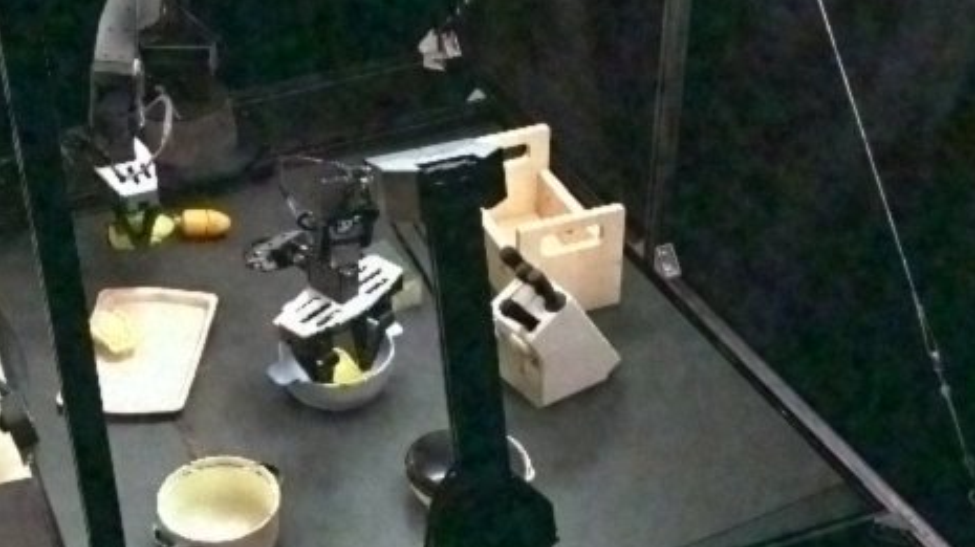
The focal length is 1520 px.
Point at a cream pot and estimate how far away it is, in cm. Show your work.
Location: (229, 501)
Endpoints: (157, 509), (278, 522)
Size in the image = sqrt((278 - 157)^2 + (522 - 509)^2) = 122 px
Real size: about 11.5 cm
Depth = focal length * real size / size in the image = 1520 * 11.5 / 122 = 143.3 cm
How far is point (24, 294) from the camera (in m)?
1.825
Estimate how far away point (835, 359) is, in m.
1.481
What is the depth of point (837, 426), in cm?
151.5
